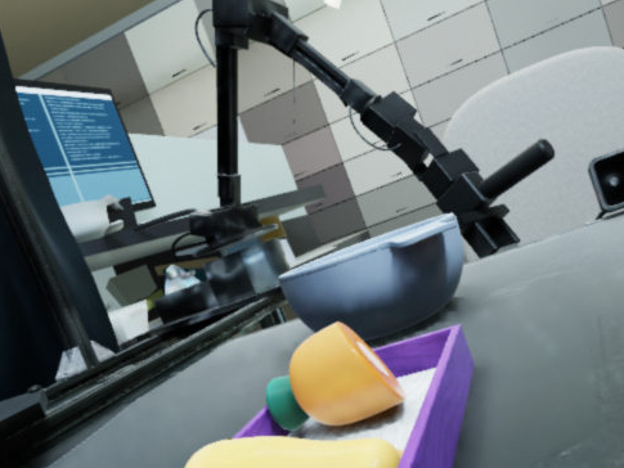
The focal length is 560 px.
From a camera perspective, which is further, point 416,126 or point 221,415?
point 416,126

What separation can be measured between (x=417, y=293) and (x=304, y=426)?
123 millimetres

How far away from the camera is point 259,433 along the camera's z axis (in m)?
0.194

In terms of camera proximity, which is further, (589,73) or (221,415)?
(589,73)

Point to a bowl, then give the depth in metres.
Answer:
(373, 270), 0.306 metres

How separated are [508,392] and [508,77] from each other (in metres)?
1.018

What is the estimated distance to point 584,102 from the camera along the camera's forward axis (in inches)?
40.27

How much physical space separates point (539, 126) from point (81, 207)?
904mm

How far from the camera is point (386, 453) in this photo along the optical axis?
130 mm

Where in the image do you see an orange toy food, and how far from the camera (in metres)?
[337,385], 0.181 metres

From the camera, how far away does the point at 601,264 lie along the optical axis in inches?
12.13

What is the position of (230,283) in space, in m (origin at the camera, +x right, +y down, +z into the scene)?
(-0.105, 0.067, 0.758)

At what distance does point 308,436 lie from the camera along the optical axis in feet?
0.657

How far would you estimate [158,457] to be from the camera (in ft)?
0.868

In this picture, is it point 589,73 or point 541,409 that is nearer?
point 541,409

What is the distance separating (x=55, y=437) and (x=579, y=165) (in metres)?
0.958

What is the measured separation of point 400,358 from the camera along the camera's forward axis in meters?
0.227

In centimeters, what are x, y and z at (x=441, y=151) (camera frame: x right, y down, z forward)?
(14.6, -9.2, 62.9)

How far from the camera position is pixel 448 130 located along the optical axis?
44.24 inches
